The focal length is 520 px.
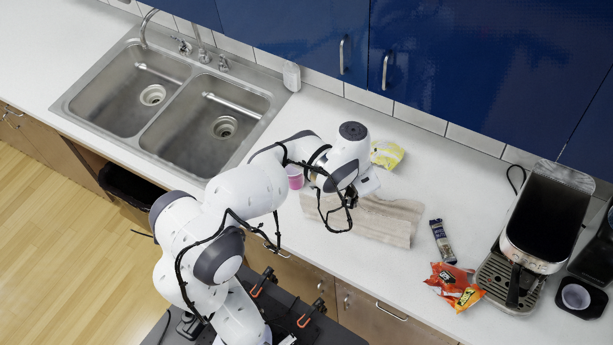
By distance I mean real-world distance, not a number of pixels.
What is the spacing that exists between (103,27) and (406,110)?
1402 millimetres

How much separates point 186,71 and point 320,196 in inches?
33.99

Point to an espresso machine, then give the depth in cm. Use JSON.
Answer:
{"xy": [547, 247], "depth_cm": 128.3}

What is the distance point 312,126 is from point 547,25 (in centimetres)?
112.3

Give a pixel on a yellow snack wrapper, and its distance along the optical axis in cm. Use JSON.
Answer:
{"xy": [388, 159], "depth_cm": 172.9}

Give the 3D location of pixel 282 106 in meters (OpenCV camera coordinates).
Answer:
(-0.092, -0.252, 1.984)

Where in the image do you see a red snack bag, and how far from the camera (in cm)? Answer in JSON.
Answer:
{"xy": [450, 281], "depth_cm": 147.0}

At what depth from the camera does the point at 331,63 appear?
1250 millimetres

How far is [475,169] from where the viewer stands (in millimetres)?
1770

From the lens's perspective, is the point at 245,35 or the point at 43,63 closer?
the point at 245,35

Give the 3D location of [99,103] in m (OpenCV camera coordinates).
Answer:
(-0.876, -0.293, 2.213)

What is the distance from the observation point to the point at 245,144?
1.90 meters

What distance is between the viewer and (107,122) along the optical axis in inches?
85.57

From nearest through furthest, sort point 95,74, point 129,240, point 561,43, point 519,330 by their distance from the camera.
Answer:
point 561,43, point 519,330, point 95,74, point 129,240

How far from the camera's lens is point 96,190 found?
106.89 inches

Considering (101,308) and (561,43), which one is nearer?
(561,43)

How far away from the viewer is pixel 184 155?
2.05 m

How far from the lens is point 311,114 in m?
1.96

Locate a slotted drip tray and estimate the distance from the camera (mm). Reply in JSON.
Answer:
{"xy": [521, 300], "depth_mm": 1475}

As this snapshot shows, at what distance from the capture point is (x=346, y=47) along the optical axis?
1177 mm

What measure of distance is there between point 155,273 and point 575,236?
1004mm
